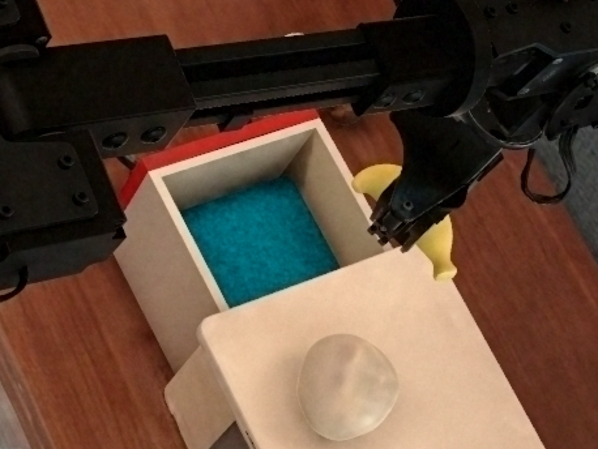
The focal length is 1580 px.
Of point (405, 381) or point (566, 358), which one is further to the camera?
point (566, 358)

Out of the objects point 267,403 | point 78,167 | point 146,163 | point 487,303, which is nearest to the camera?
point 78,167

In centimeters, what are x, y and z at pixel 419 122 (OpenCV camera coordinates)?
(5.3, -4.5, 69.4)

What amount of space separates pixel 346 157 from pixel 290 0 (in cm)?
11.8

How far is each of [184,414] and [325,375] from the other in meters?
0.127

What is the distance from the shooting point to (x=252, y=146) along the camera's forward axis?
0.878m

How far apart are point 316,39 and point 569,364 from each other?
0.508 meters

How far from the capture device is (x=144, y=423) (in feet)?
2.876

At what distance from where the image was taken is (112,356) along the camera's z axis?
88.7 cm

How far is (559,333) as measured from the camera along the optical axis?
1005 millimetres

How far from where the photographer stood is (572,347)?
100.4cm

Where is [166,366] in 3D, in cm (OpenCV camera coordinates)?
(-7.5, 8.1, 89.6)

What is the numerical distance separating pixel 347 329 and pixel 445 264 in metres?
0.103

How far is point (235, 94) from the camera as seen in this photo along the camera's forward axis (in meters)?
0.516

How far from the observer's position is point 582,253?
1.040 meters

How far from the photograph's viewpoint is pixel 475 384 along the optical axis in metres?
0.844

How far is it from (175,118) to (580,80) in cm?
18.7

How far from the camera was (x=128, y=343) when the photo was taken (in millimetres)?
894

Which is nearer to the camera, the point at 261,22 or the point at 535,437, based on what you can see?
the point at 535,437

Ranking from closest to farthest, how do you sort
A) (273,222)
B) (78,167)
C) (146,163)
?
1. (78,167)
2. (146,163)
3. (273,222)

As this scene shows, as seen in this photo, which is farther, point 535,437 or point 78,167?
point 535,437

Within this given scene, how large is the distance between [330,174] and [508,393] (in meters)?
0.161

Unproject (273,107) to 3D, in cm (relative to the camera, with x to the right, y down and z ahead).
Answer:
(-0.9, -4.0, 53.8)
